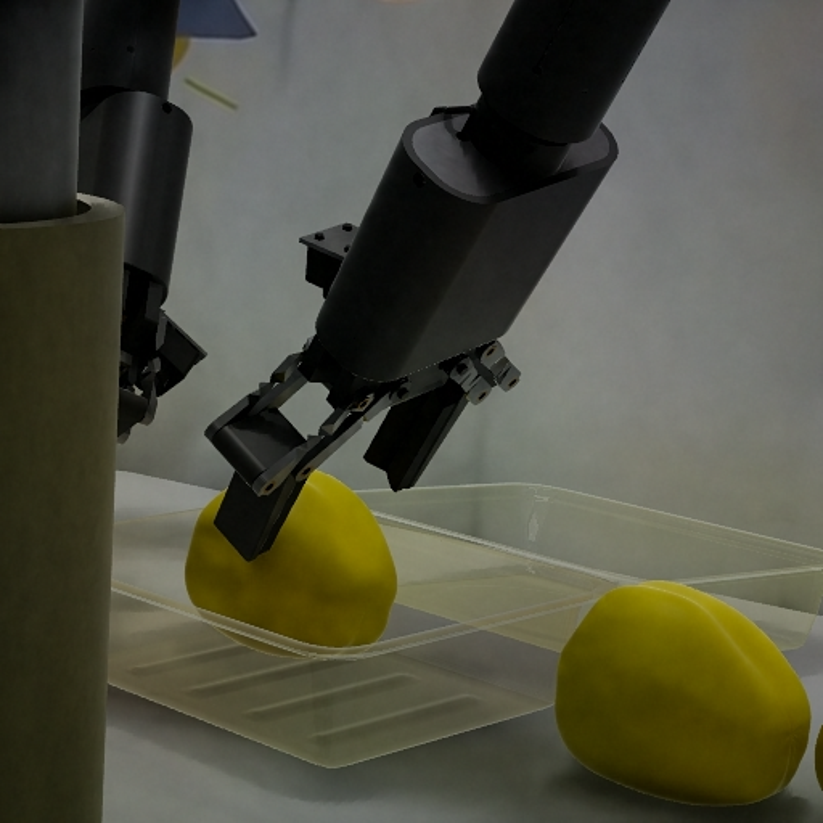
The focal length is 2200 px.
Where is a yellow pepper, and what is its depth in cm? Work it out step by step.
Pixel: (688, 732)
Edge pixels: (562, 649), (806, 746)
Span in the image = sqrt((806 - 562)**2 + (746 - 649)**2) = 263 px
Real span ~ 9.1 cm
Depth = focal length * real span / span in the image = 2200 * 9.1 / 263 = 76.1 cm
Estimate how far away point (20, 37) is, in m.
0.405
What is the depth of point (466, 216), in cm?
75.7
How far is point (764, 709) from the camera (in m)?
0.751
